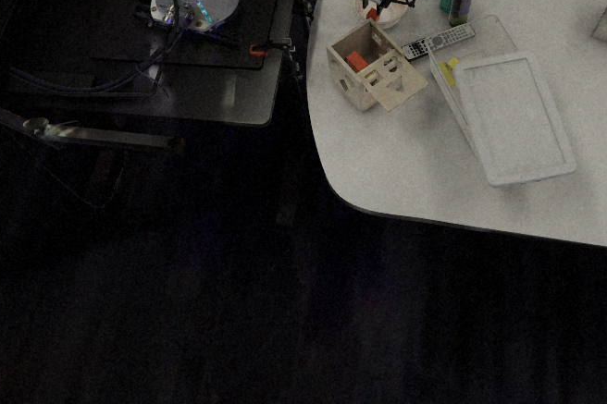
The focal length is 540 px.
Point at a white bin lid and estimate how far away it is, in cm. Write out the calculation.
Position in the image: (528, 111)
Edge pixels: (470, 133), (554, 104)
Size in the image = √((554 − 470)² + (133 − 104)²) = 89 px
True size ≈ 20.7 cm
Depth = focal length × true size ÷ size in the image = 540 × 20.7 ÷ 89 = 125.6 cm
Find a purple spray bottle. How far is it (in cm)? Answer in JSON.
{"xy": [456, 8], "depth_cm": 143.3}
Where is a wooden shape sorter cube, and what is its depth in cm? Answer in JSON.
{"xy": [340, 67], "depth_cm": 135.0}
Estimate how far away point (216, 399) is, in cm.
188.5
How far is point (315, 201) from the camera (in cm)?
214.5
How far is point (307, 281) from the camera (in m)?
2.021
